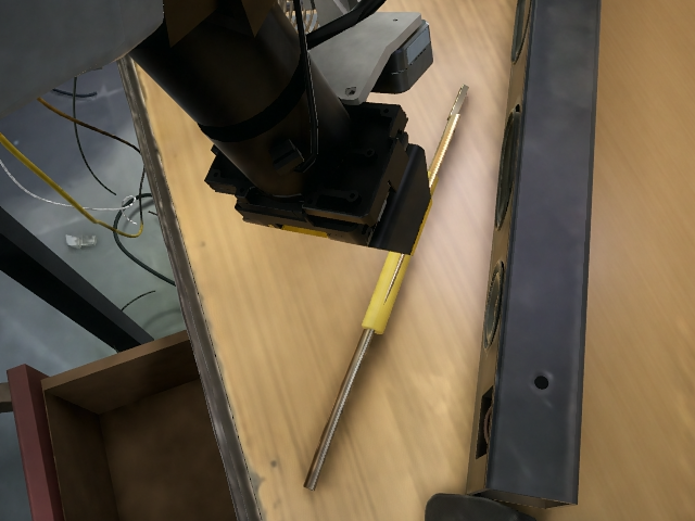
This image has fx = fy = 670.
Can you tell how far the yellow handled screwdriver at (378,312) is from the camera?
Roughly 442 millimeters.
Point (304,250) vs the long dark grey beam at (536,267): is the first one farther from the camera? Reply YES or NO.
YES.
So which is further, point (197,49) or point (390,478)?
Point (390,478).
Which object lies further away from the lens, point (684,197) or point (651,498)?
Point (684,197).
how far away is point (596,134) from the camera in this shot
Roughly 501 millimeters.
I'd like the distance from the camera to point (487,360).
Roughly 407 millimeters.
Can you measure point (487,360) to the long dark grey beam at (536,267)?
Roughly 65 millimeters.
